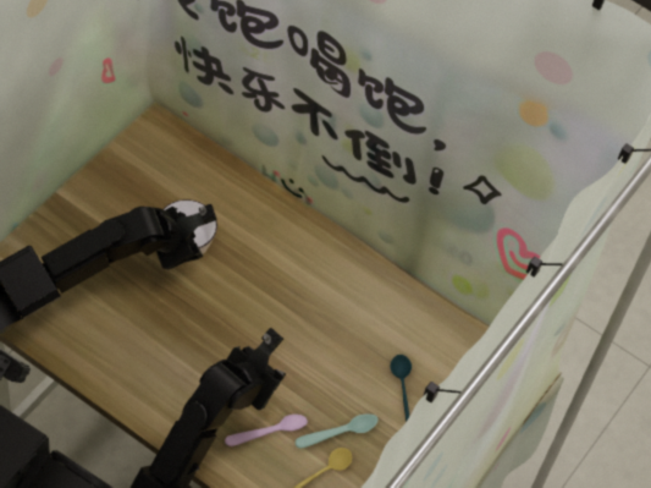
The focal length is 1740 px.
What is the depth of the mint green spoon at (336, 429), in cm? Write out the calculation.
Real size ≈ 15.6 cm
Endpoints: (295, 440), (377, 420)
Size in the image = sqrt((377 - 295)^2 + (440 - 420)^2) = 84 px
Depth = focal length * real size / size in the image = 1740 * 15.6 / 84 = 323.1 cm
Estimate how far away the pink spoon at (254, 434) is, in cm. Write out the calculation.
Real size ≈ 15.4 cm
Endpoints: (226, 444), (305, 418)
Size in the image = sqrt((305 - 226)^2 + (444 - 418)^2) = 83 px
Depth = focal length * real size / size in the image = 1740 * 15.4 / 83 = 322.8 cm
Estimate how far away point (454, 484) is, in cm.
285.9
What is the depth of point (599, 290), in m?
4.325
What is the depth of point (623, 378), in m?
4.196
